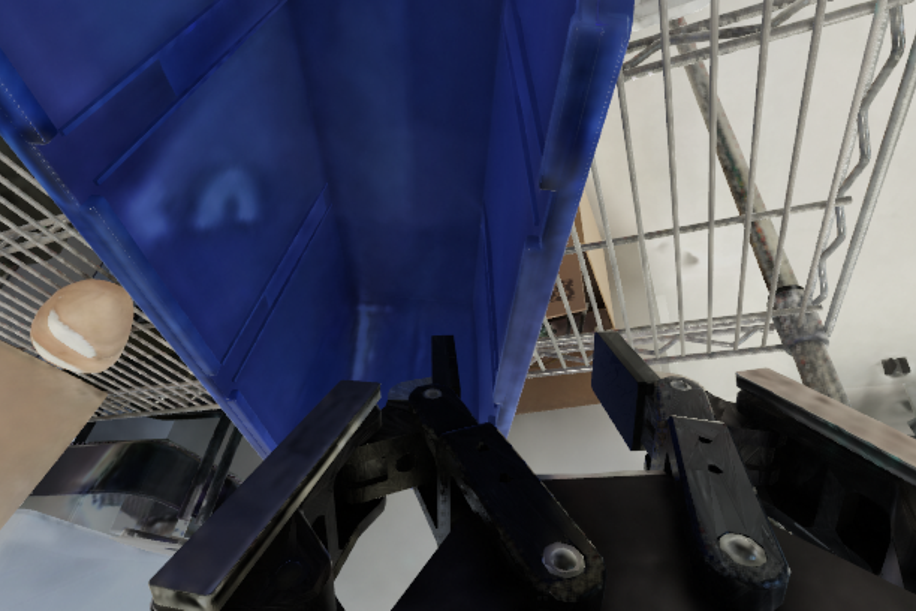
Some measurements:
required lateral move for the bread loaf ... left
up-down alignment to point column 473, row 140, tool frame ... up 7 centimetres
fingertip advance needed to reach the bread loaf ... 21 centimetres
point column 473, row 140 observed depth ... 26 centimetres
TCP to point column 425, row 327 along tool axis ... 19 centimetres
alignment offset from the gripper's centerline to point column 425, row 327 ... left 4 centimetres; down 6 centimetres
